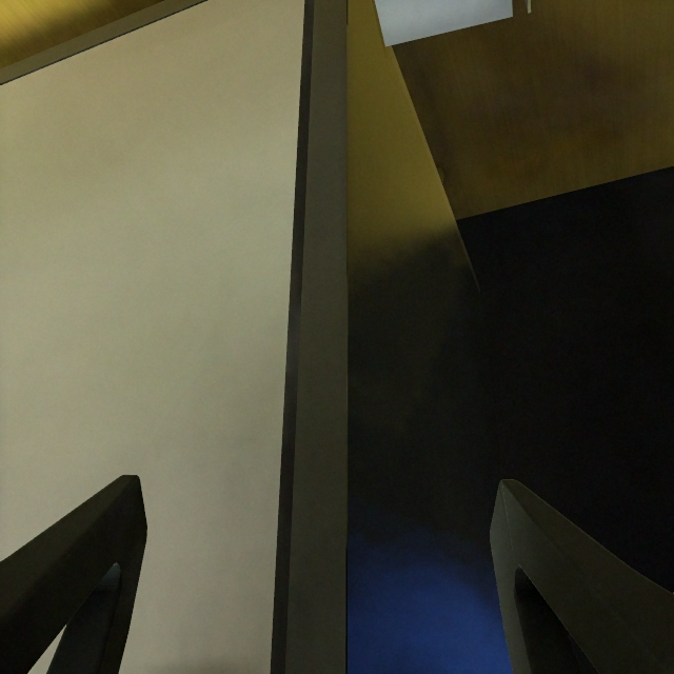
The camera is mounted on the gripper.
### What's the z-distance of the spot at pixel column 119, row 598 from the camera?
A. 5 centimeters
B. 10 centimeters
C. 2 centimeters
B

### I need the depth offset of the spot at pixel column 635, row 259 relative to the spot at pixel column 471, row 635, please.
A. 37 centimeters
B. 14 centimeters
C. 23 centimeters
A

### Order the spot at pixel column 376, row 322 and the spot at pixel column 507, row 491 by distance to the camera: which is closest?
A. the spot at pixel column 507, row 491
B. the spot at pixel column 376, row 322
A

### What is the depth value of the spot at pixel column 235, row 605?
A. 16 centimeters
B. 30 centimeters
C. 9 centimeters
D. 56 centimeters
A

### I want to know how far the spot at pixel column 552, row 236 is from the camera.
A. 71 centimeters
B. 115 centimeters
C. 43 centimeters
A

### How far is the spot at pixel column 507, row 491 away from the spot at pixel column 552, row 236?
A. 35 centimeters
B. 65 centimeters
B

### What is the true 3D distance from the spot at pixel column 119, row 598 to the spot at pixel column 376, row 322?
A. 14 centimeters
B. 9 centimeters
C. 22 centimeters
A

